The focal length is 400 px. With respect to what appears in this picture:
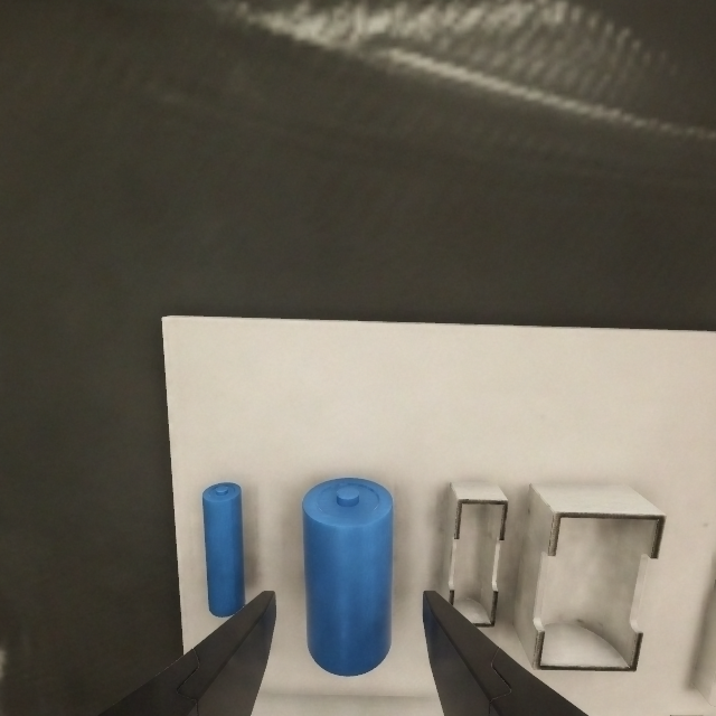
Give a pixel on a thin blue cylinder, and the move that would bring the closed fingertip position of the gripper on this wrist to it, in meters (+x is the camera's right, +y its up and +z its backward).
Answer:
[227,529], offset (-0.045, 0.016, -0.016)

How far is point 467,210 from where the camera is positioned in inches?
5.76

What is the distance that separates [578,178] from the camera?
14.4 cm

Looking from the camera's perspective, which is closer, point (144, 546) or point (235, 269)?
point (235, 269)

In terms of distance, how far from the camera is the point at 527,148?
142 millimetres

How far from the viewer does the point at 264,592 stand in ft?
0.426

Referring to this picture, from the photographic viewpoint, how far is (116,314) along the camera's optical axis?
0.503 feet

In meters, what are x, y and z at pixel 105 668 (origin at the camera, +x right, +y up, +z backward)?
(-0.115, -0.142, -0.185)

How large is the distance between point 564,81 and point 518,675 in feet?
0.572

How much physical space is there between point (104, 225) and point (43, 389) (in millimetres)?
70

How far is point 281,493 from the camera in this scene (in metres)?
0.161

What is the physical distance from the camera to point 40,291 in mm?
152

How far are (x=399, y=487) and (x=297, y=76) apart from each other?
154 millimetres

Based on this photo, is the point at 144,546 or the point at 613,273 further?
the point at 144,546

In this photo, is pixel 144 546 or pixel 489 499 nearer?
pixel 489 499

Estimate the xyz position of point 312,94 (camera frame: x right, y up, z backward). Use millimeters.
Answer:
(-16, 91, -139)

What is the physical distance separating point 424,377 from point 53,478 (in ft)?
0.514

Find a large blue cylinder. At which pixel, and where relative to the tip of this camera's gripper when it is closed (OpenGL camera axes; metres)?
[356,562], offset (0.002, 0.014, 0.003)

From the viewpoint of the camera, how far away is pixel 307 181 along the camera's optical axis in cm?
14.4
